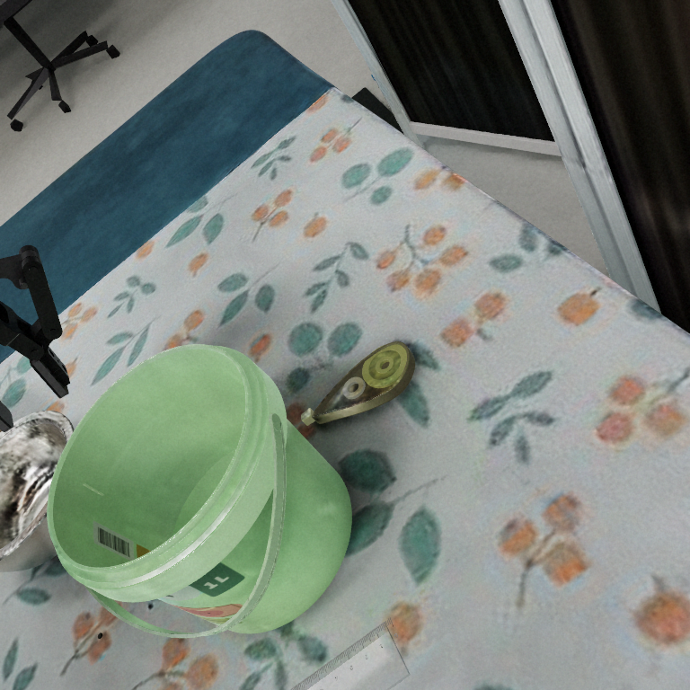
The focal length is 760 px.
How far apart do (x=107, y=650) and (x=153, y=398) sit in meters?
0.17

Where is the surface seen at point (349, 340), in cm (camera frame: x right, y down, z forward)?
(0.3, -0.3, 56.1)

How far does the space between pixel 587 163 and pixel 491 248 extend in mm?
388

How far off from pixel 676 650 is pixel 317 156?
534mm

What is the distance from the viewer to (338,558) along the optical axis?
44.8 cm

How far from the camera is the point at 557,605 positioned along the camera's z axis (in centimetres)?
37.5

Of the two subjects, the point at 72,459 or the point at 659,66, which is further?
the point at 659,66

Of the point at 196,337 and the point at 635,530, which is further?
the point at 196,337

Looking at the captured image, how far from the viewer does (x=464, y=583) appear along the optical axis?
1.333 ft

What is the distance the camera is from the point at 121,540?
458 millimetres

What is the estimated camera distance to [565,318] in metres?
0.47

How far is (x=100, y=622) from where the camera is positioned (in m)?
0.52

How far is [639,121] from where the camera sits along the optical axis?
78.1 cm

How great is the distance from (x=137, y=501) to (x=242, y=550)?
0.12m

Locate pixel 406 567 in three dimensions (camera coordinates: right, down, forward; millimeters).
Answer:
(35, 125, 429)

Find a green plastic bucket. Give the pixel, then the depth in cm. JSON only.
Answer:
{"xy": [235, 526], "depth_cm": 36.8}

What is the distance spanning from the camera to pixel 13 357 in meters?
0.81

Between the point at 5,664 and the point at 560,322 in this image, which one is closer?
the point at 560,322
